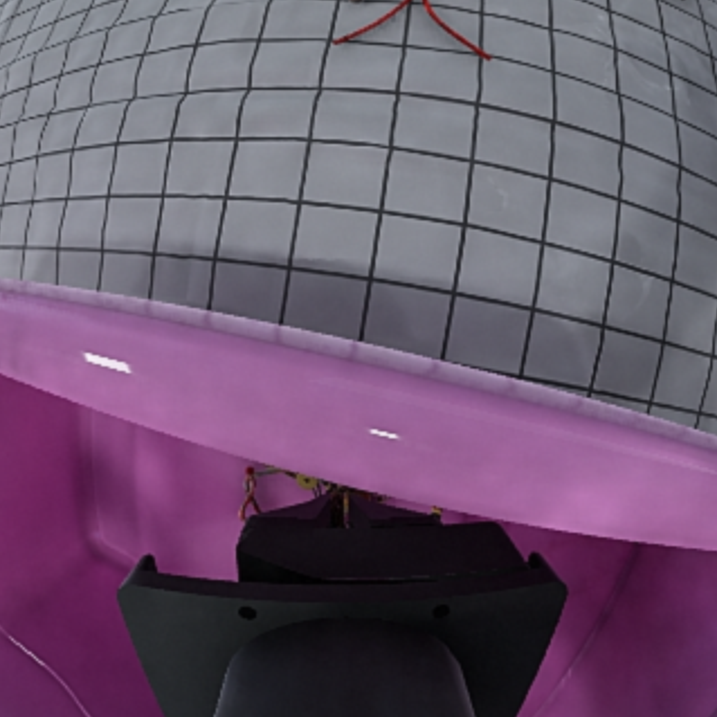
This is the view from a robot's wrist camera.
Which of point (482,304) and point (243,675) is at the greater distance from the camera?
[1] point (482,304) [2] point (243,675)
1
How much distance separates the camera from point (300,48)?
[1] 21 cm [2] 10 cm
1
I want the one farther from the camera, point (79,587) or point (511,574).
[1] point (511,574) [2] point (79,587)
2
